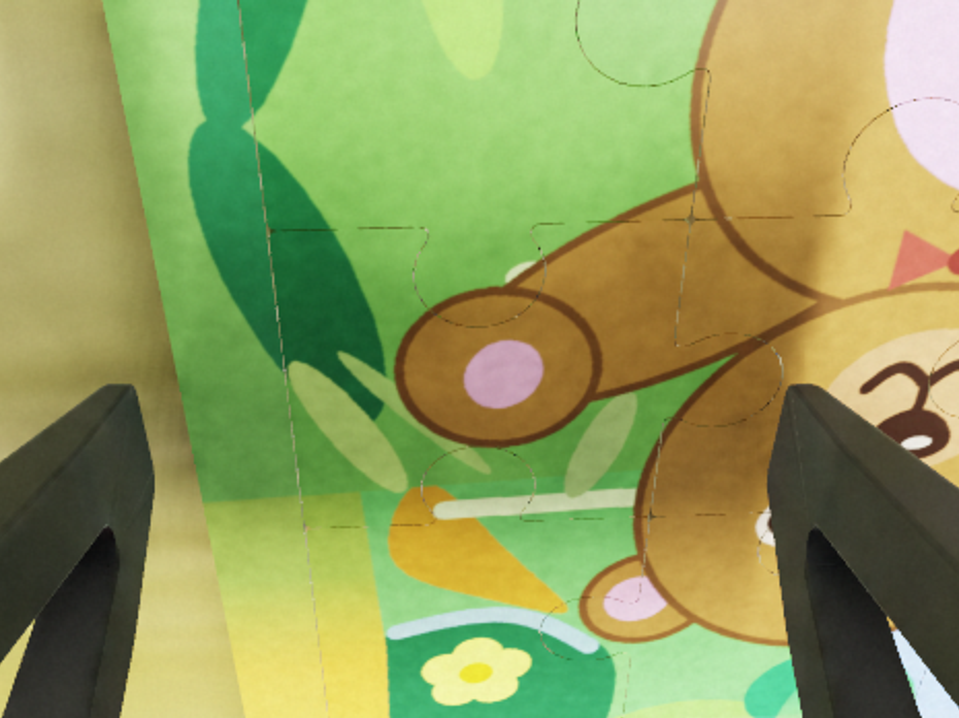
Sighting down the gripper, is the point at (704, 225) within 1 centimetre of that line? No
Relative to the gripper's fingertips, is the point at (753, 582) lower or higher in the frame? Lower
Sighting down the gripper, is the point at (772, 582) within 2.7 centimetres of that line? No
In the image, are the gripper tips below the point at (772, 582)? No
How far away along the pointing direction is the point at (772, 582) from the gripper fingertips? 0.8 centimetres
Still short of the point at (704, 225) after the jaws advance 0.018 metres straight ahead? No
